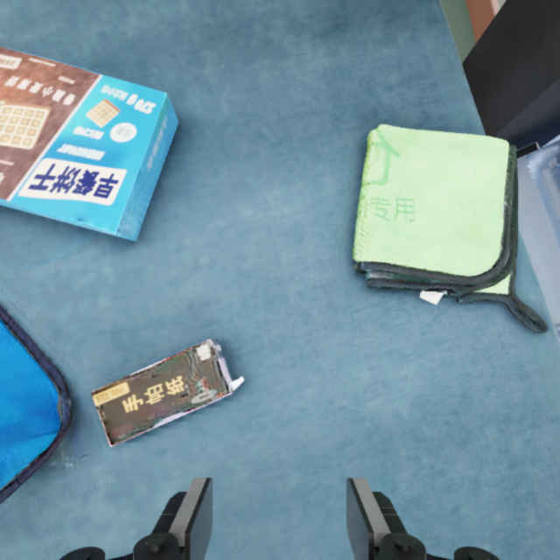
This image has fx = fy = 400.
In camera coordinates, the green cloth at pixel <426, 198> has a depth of 375 mm.
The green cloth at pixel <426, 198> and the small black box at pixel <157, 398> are 297 mm apart.
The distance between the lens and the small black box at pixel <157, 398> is 336 mm.
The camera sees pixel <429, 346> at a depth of 381 mm.
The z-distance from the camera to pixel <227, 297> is 383 mm.
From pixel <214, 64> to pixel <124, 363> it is 312 mm.
